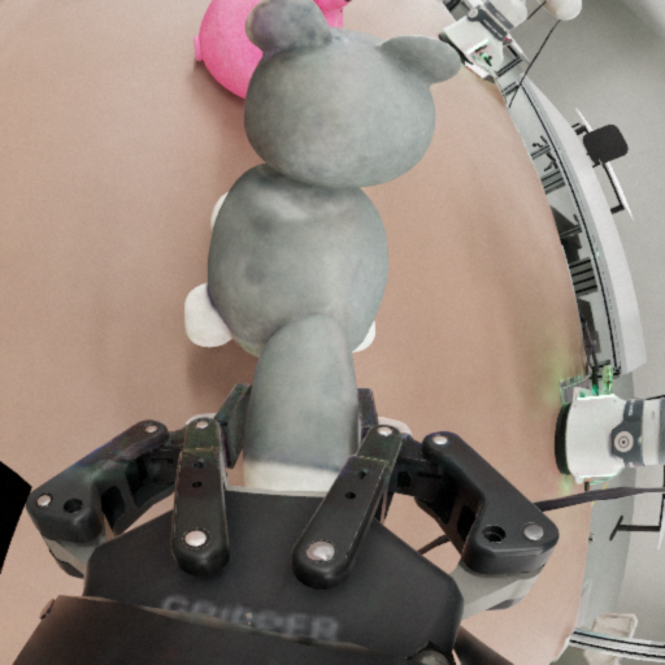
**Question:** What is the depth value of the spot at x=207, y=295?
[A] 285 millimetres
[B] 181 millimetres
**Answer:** B

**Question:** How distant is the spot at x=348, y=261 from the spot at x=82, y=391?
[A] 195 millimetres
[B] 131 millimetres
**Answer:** A

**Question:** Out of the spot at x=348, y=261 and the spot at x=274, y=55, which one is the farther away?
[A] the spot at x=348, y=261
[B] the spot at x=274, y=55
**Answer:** A

